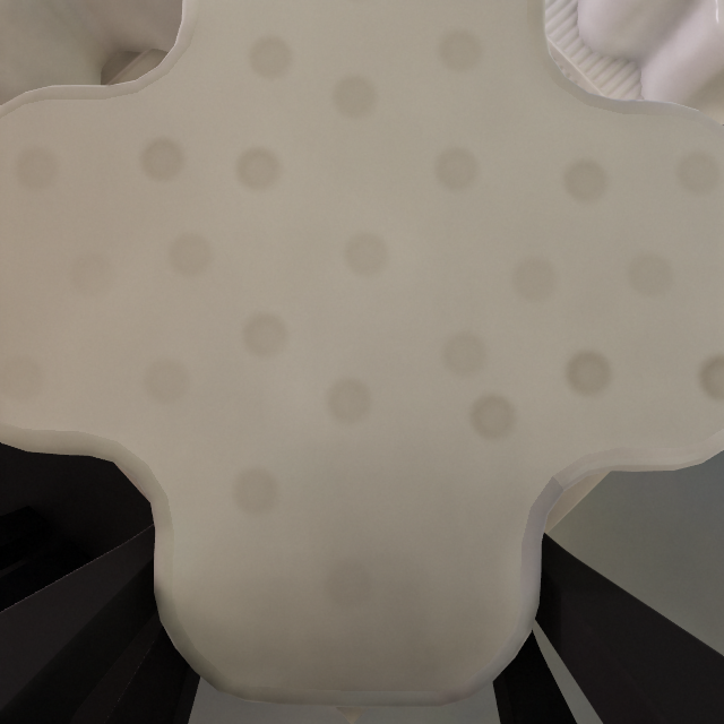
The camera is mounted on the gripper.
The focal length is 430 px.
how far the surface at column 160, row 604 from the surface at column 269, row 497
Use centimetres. ~2.3 centimeters.
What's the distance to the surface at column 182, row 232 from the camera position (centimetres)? ~6.4 centimeters.
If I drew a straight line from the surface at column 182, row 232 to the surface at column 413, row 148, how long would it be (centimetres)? ~3.7 centimeters.
